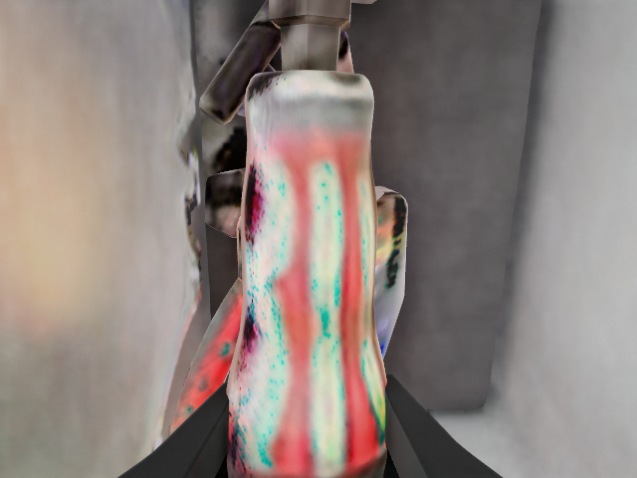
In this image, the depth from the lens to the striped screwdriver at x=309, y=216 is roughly 0.084 m.
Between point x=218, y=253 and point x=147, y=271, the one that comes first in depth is point x=147, y=271.
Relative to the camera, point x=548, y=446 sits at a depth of 0.141 m.
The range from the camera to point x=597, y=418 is 0.117 m.
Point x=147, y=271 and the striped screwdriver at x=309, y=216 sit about 0.074 m from each other.
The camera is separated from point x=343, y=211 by 0.086 m.
